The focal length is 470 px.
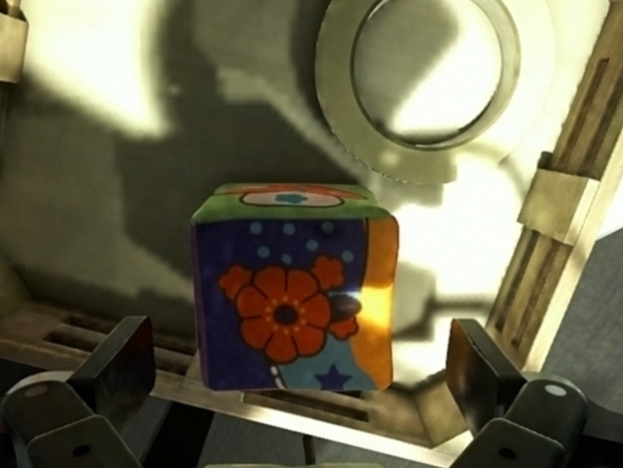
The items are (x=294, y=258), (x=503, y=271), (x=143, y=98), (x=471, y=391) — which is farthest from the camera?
(x=503, y=271)

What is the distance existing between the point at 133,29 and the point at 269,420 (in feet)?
0.669

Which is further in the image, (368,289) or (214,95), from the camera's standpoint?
(214,95)

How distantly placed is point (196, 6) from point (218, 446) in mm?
1112

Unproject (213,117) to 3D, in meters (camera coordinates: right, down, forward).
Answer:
(-0.051, -0.060, 0.243)

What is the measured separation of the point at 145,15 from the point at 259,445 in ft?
3.594

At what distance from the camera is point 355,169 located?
0.250m

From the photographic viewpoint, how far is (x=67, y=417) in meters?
0.083

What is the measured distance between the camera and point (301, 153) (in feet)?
0.813

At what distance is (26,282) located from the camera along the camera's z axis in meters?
0.263

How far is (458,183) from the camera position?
0.252 meters

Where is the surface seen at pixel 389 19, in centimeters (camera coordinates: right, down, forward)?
(3.9, -10.6, 23.3)

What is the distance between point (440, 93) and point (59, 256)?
8.78 inches

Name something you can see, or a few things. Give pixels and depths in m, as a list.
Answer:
- colourful cube [260,325]: 0.187 m

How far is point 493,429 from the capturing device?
74 mm

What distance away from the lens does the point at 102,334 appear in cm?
24.9

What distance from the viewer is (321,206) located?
182mm

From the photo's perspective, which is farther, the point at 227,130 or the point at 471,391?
the point at 227,130
